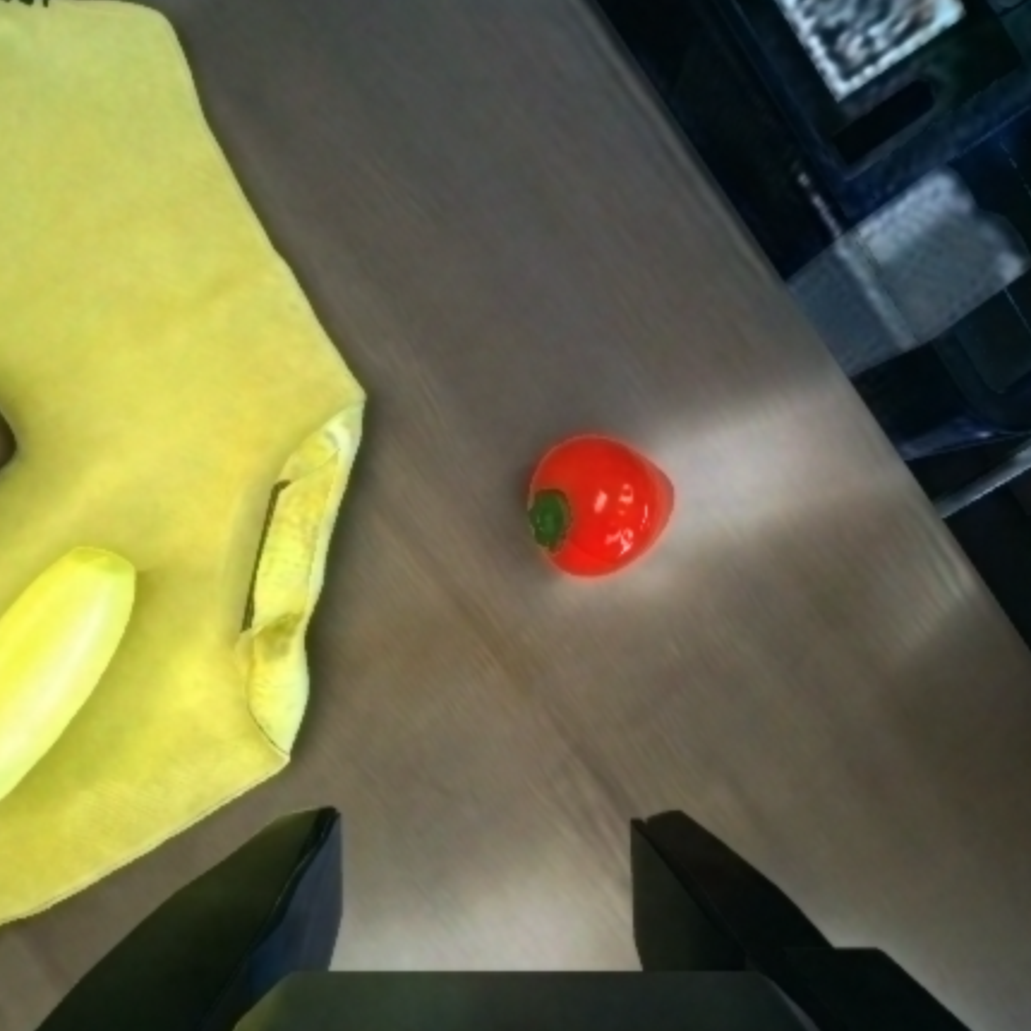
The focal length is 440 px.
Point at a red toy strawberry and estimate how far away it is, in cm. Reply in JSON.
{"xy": [610, 502], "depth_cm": 11.2}
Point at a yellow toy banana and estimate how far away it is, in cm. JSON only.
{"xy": [41, 677], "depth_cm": 12.0}
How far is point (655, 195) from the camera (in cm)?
15.3
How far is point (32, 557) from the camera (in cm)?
14.7
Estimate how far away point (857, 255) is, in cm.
13.3
